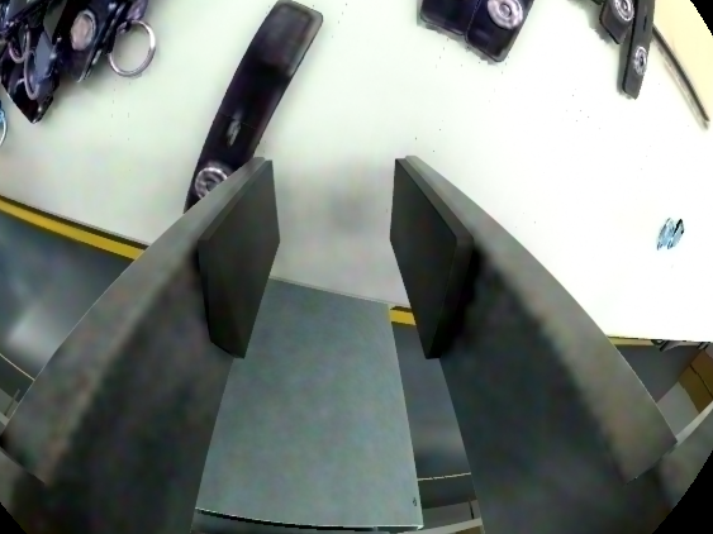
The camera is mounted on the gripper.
<question>Where do I need to move, side to side and up and down, to be pointing at the black strap at 260,62 in inches?</question>
<answer>left: 1.0 and up: 1.8</answer>
<question>Quick one: fingertip distance to the spot at 570,195 in inches? Leave out the unit.</question>
<answer>4.6</answer>
<question>How does the arm need to move the fingertips, in the gripper frame, to reach the spot at 379,290 in inches?</question>
<answer>right: 0.8, down: 2.1 and forward: 0.8</answer>
<question>If the hand keeps moving straight where it points, how far until the fingertips are level with the black strap at 260,62 in inches? Leave out the unit.</question>
<answer>0.6</answer>
